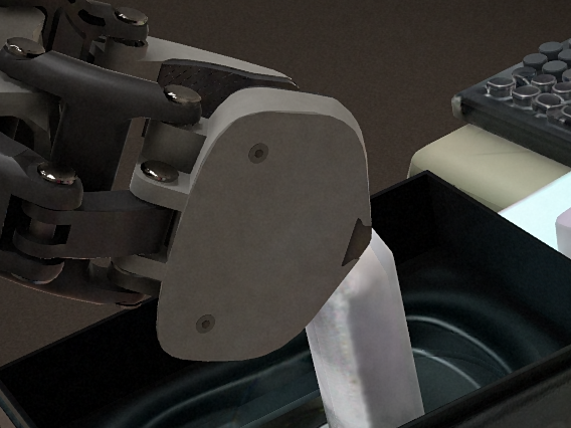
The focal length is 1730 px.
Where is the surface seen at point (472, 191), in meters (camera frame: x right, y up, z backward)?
(0.118, 0.014, -1.090)

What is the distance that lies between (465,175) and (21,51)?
0.783m

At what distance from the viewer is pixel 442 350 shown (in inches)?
22.71

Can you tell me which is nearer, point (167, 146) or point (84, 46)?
point (167, 146)

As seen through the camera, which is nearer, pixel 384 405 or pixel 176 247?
pixel 176 247

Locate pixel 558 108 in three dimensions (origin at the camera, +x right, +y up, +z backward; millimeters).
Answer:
(177, 69, -1120)

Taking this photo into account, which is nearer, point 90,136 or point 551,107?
point 90,136

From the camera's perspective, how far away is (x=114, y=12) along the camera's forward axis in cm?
40.6

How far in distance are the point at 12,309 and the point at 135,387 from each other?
1.646m

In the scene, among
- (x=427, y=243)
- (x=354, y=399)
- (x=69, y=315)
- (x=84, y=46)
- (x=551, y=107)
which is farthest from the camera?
(x=69, y=315)

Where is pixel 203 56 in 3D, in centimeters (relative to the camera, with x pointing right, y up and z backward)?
(-2.0, 3.8, -41.8)

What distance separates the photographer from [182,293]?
35.5 centimetres

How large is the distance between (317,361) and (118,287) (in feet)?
0.553

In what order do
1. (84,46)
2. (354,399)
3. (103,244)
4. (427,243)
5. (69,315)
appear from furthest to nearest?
(69,315)
(427,243)
(354,399)
(84,46)
(103,244)

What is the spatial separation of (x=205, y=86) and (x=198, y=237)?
0.245 feet

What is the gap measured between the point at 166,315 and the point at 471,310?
0.235 m

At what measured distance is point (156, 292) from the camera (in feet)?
1.192

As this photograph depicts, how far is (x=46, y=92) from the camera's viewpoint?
13.70 inches

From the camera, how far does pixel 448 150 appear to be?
114.3 centimetres

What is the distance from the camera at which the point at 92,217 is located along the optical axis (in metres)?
0.335

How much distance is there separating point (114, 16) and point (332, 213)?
78 mm

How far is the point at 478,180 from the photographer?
3.613ft

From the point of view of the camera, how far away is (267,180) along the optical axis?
0.351 meters
